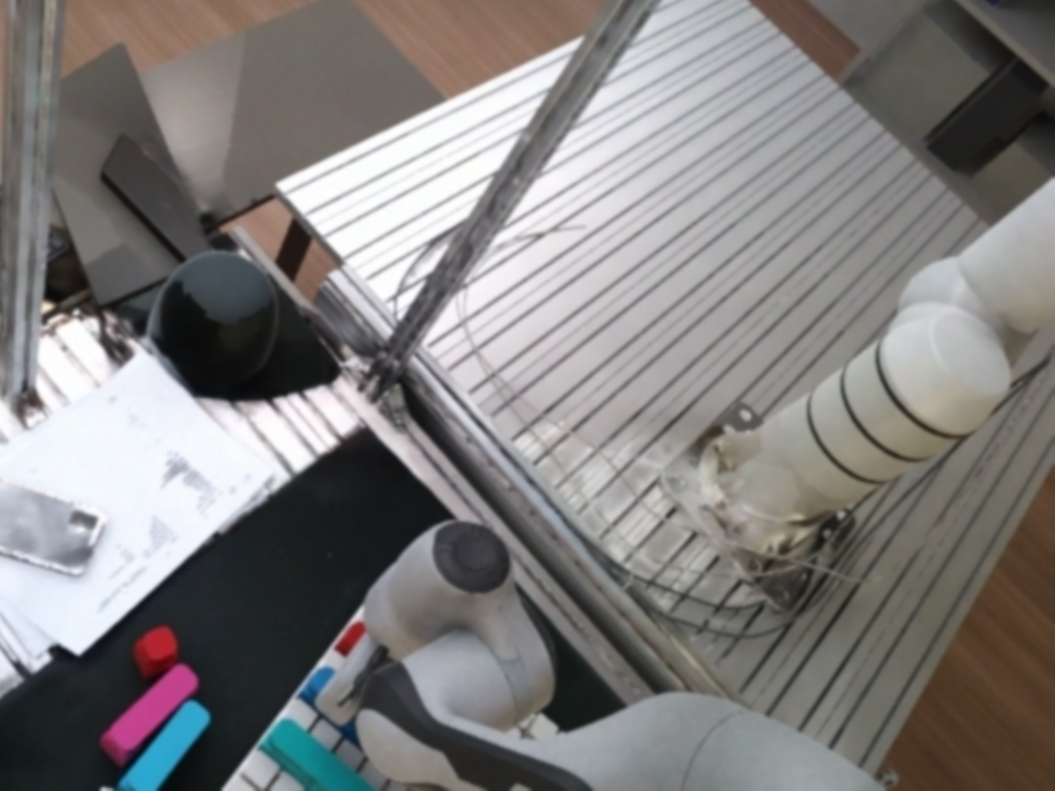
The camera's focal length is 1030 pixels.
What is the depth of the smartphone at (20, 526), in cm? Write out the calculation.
Physical size ~ 7.7 cm
Edge pixels: (11, 558), (33, 489)
Size in the image = sqrt((33 - 11)**2 + (558 - 489)**2) = 72 px
Distance from the camera = focal length * physical size / size in the image = 1030 * 7.7 / 72 = 110.2 cm
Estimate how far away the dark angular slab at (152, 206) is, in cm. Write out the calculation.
Physical size ~ 7.0 cm
Edge pixels: (138, 220), (175, 184)
Size in the image = sqrt((175 - 138)**2 + (220 - 184)**2) = 52 px
Distance from the camera = focal length * physical size / size in the image = 1030 * 7.0 / 52 = 138.7 cm
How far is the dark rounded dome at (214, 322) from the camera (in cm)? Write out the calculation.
Physical size ~ 20.1 cm
Edge pixels: (175, 272), (274, 400)
Size in the image = sqrt((274 - 175)**2 + (400 - 272)**2) = 162 px
Distance from the camera = focal length * physical size / size in the image = 1030 * 20.1 / 162 = 127.8 cm
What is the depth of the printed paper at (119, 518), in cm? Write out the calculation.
Physical size ~ 21.1 cm
Edge pixels: (42, 435), (169, 573)
Size in the image = sqrt((169 - 42)**2 + (573 - 435)**2) = 188 px
Distance from the camera = focal length * physical size / size in the image = 1030 * 21.1 / 188 = 115.6 cm
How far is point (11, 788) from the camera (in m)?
0.962
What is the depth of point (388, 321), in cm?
132.2
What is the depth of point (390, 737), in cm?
81.2
